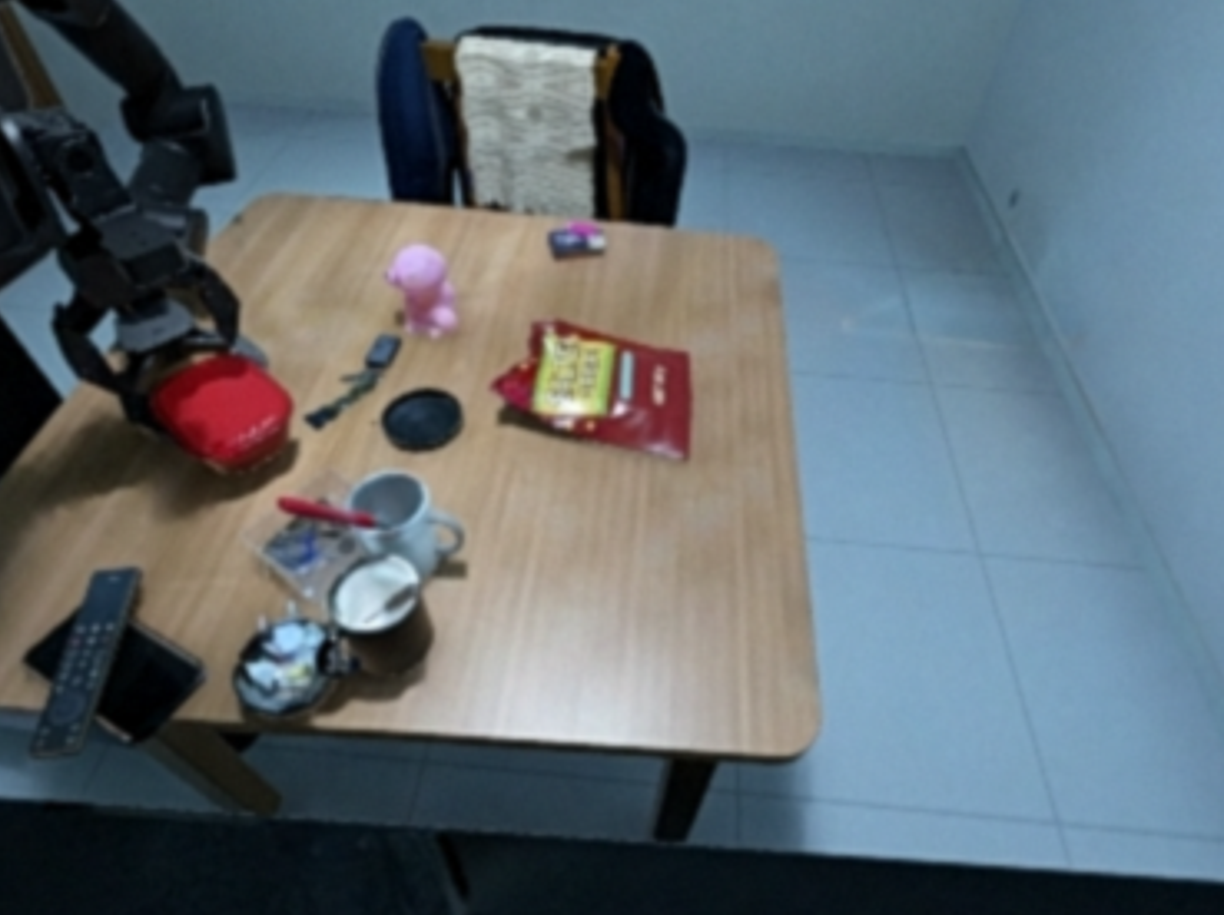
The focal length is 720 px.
Question: width check, the red snack bag vs 400 mm: is it wider
Return a boolean.
Answer: False

Question: what's the real distance the black mug at (349, 591) to the black tv remote at (87, 684)
Answer in millimetres. Leave out the unit.
Answer: 239

Question: What depth would a depth sensor at the camera report for the red snack bag? Answer in millimetres. Leave out the unit.
Answer: 900

